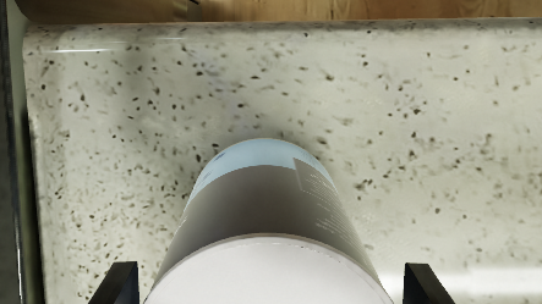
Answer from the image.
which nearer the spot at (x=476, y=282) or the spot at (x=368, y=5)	the spot at (x=476, y=282)
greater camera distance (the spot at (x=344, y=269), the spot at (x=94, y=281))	the spot at (x=94, y=281)
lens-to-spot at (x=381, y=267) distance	11.8 inches
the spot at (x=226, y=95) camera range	10.8 inches
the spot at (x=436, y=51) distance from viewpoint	10.6 inches
